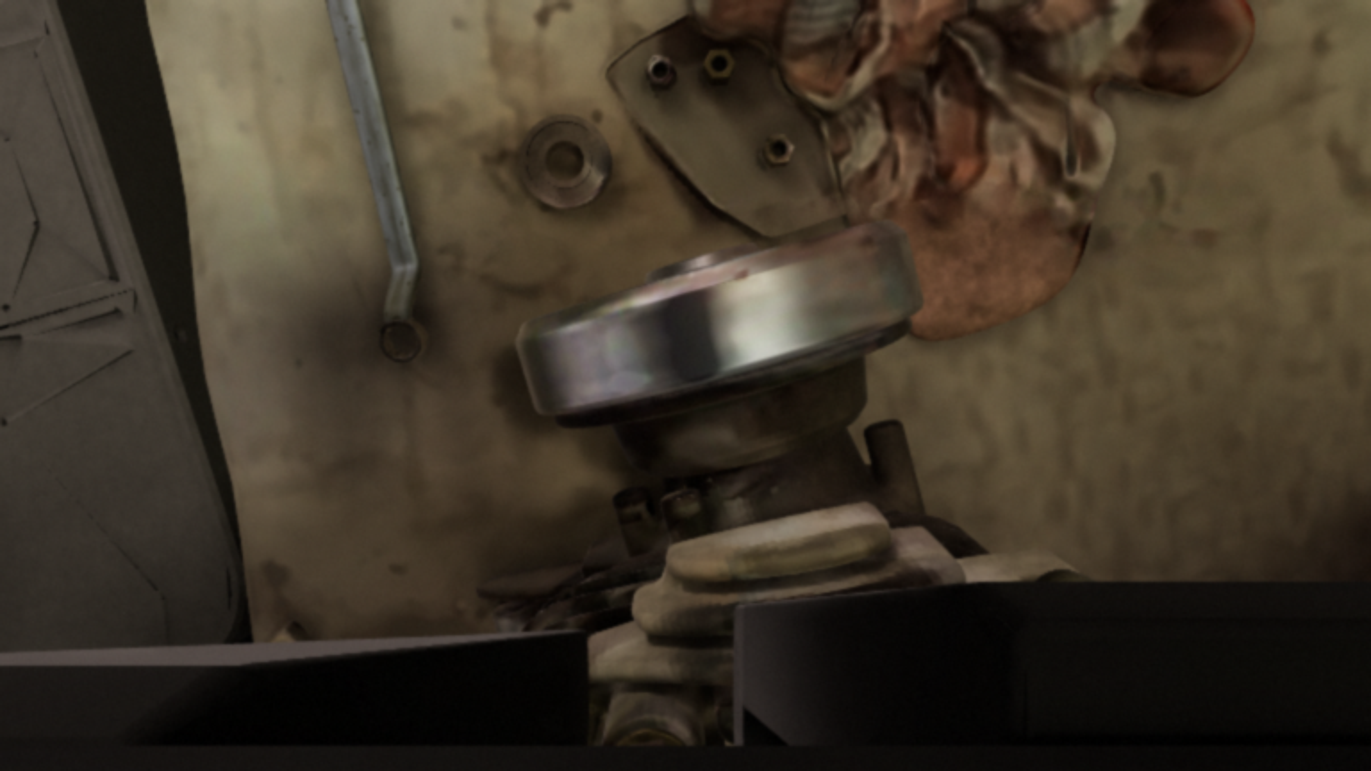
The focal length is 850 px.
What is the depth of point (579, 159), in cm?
33.5
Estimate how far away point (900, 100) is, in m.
0.31
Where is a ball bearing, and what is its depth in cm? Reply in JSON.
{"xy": [557, 134], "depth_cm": 32.4}
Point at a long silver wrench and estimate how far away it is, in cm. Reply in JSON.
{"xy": [359, 79], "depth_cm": 31.8}
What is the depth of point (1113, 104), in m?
0.33
